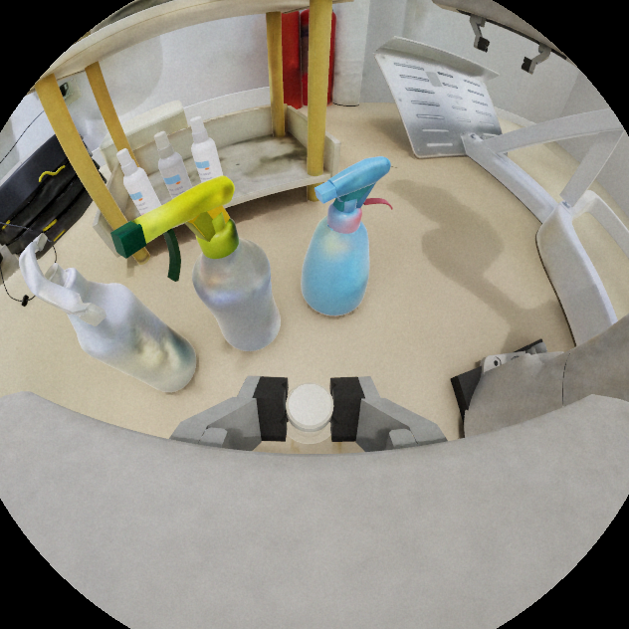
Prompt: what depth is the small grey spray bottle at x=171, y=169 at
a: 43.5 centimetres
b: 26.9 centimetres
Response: b

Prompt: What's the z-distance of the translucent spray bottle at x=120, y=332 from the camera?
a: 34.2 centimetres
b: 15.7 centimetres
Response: b

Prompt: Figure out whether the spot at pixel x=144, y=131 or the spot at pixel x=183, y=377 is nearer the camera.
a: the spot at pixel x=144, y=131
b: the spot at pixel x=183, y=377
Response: b

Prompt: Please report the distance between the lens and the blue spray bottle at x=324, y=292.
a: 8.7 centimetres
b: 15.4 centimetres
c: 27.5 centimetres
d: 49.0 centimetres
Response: c

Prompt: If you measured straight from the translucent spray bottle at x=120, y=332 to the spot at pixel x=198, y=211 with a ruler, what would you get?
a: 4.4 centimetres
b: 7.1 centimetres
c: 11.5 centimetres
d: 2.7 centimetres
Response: c

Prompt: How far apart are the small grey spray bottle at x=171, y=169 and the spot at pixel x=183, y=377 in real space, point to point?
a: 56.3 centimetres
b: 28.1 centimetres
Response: b

